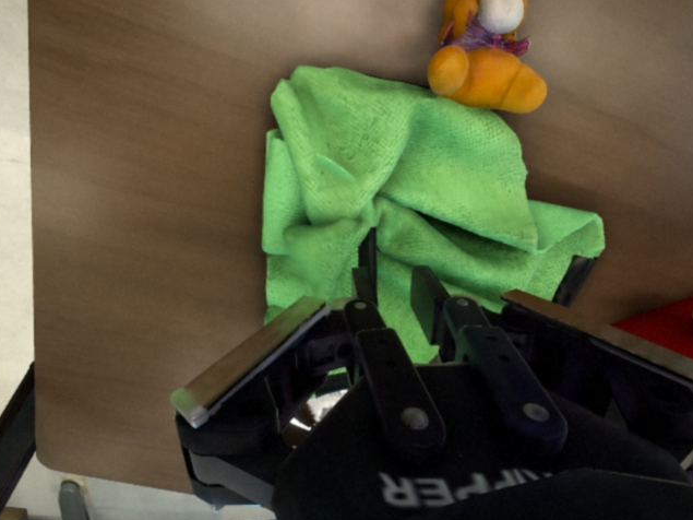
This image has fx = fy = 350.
how about pixel <301, 493>, is it farther than 0.03m from the camera yep
Any idea how far pixel <301, 493> is from the orange plush toy at <475, 65>? 0.181m
Ranking pixel <613, 141> and the orange plush toy at <475, 65> by distance from the camera, which comes out farther? pixel <613, 141>
From pixel <39, 508>, how far is pixel <257, 189>? 1.851m
How far from the camera would you say pixel <684, 6> is? 0.193m
Looking at this photo, would you say pixel <39, 508> is nearer to the camera than pixel <20, 60>? nope
Pixel <248, 519>: more than 0.82m from the lens or not? yep
What is the distance between the camera and pixel <257, 189>? 0.210m
